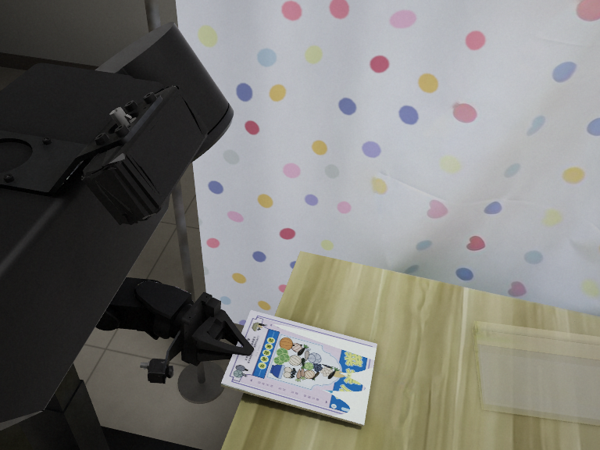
- From where the camera stands, is the point at <401, 315> or the point at <17, 291> closer?
- The point at <17, 291>
- the point at <198, 259> or the translucent plastic sheet seen at <521, 387> nearer to camera
- The translucent plastic sheet seen at <521, 387>
- is the point at <517, 444> further away than 0.5 metres from cam
(yes/no)
- Yes
- Work out how far the point at <58, 244> is from the camera's viewpoint.
- 0.337 metres
- From the camera's point of view, is the point at <196, 280> more than 0.8 metres away? (yes/no)
- Yes
- distance camera the point at <405, 288>
- 0.978 metres
